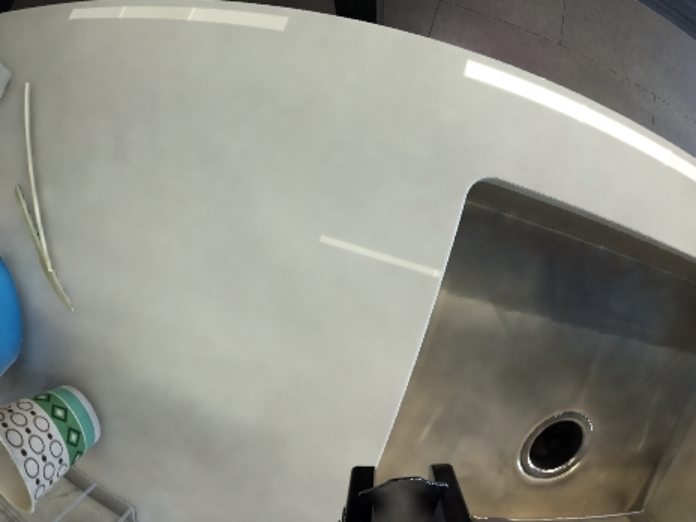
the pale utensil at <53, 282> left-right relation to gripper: left
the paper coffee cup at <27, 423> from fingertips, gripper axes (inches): left 10.7, then down 2.3, then forward 2.3
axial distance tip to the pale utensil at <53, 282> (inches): 5.0
